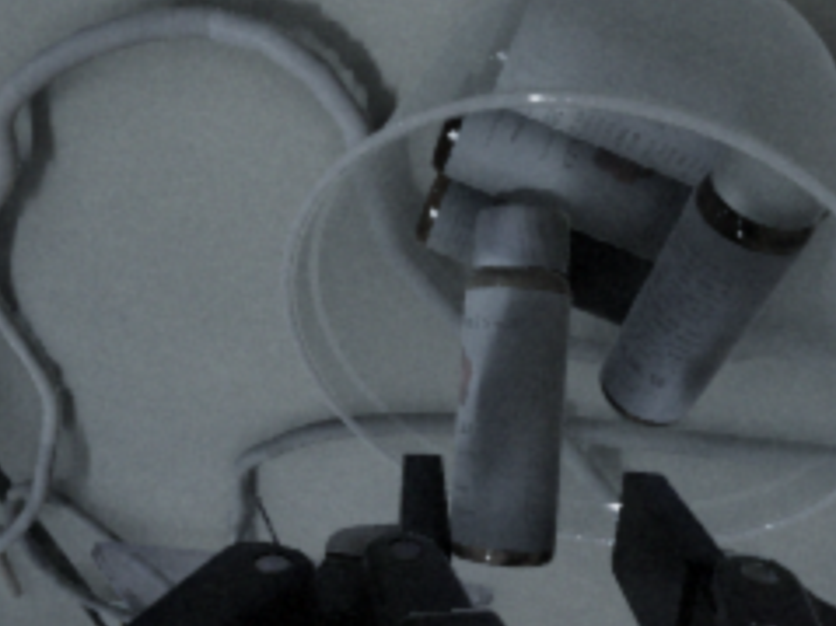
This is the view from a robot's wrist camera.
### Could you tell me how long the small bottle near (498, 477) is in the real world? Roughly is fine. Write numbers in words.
Eight centimetres.

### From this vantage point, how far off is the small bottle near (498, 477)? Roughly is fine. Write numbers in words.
Eighteen centimetres.

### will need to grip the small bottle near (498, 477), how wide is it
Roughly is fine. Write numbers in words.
Two centimetres.

